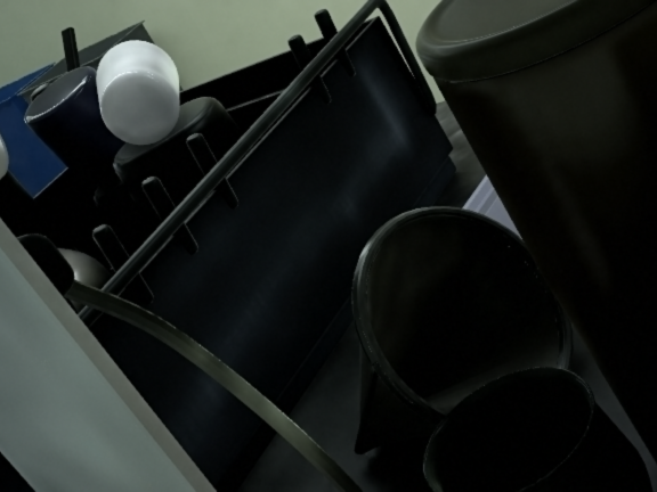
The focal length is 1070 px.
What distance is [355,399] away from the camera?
598 mm

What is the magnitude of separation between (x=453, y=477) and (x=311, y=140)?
293 millimetres

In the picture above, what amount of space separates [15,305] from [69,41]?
0.647m

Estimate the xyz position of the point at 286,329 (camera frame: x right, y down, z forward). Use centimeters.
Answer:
(-2.4, 4.9, 62.4)

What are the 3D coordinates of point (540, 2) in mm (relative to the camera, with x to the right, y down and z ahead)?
(63, -73, 318)

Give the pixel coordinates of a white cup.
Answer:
[153, 108]

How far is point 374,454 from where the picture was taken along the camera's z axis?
54.3 cm

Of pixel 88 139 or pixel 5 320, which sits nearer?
pixel 5 320

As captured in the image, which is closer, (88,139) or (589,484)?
(589,484)

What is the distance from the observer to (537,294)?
52.9 cm

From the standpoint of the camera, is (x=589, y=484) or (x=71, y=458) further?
(x=589, y=484)

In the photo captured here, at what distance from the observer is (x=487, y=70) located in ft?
1.035

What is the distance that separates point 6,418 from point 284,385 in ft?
1.075

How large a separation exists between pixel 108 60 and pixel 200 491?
0.493 meters

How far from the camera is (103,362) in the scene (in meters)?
0.260

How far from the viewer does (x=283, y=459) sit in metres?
0.586

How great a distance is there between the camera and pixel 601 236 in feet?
1.098

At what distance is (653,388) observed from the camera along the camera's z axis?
0.369m
